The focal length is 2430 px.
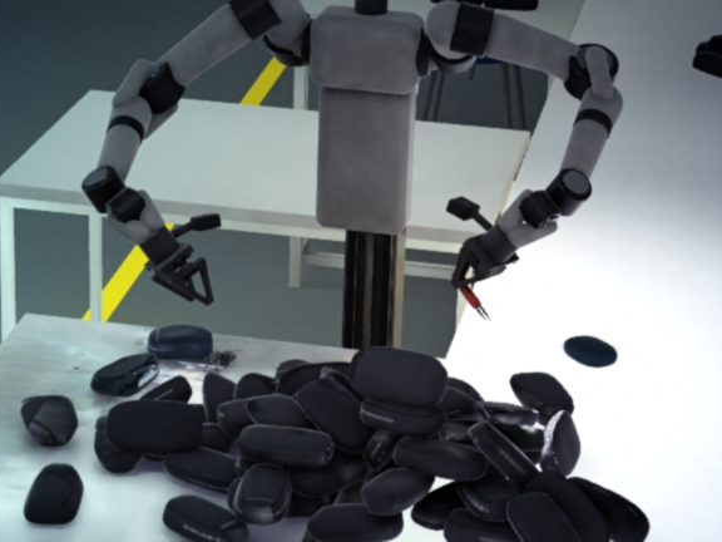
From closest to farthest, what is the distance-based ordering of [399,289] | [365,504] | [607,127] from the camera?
1. [365,504]
2. [607,127]
3. [399,289]

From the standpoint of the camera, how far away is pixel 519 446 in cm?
362.1

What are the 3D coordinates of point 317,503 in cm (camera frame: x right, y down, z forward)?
(-6.5, 35.1, 366.8)

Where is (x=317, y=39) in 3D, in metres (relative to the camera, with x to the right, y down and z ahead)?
(-0.077, -0.413, 4.344)

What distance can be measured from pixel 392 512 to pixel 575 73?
3.345 ft

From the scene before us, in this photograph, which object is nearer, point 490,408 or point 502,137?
point 490,408

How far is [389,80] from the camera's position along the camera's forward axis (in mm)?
4342

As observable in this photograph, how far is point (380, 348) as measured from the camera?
3.675 m

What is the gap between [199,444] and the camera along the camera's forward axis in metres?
3.783

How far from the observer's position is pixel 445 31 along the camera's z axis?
4.227 m

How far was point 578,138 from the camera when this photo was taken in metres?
4.097

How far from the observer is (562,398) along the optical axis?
3.959 metres

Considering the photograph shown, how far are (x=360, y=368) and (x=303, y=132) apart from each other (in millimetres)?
1764

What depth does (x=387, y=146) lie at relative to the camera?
14.498ft

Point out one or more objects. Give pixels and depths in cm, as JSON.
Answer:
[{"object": "black pouch", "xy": [201, 468], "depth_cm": 373.0}, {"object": "black case", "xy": [138, 375], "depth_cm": 406.2}, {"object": "piled pouch", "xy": [380, 419], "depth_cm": 365.0}]

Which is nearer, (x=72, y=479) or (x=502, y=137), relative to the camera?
(x=72, y=479)

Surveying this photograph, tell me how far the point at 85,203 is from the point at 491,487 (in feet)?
5.497

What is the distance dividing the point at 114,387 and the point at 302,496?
0.511m
